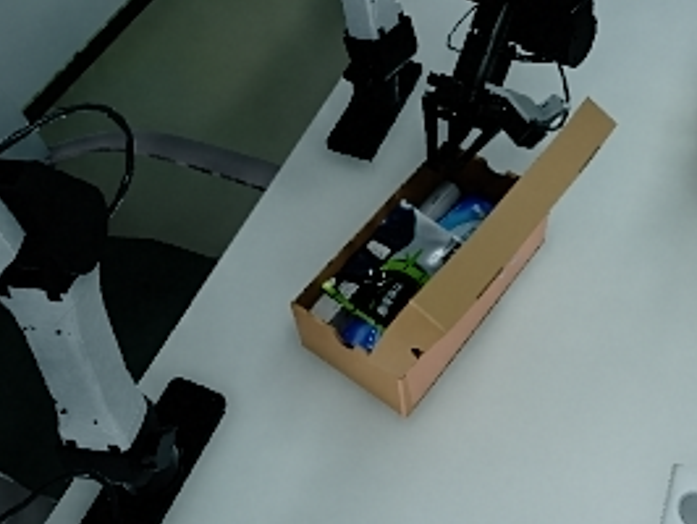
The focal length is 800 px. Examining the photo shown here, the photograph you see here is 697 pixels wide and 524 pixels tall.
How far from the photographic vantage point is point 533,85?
3.778 feet

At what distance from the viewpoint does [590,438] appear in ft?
2.751

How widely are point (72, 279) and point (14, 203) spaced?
9.9cm

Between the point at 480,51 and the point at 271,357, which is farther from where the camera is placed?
the point at 271,357

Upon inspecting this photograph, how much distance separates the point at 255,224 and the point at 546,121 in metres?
0.405

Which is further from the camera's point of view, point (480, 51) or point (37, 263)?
point (480, 51)

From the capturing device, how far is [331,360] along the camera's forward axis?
35.29 inches

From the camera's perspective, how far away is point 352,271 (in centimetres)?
89.7

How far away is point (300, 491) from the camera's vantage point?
0.832 m

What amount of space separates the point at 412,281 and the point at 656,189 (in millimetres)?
370

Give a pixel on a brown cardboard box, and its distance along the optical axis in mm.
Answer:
(452, 294), 672 mm

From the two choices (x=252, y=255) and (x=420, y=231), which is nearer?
(x=420, y=231)

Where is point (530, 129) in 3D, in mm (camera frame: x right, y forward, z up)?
(186, 804, 135)

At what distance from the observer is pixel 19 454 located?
1246mm

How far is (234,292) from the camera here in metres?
0.981

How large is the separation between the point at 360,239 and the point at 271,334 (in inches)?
6.06

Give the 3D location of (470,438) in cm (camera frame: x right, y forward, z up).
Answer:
(12.9, 84.9, -18.6)

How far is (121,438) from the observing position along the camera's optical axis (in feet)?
2.244
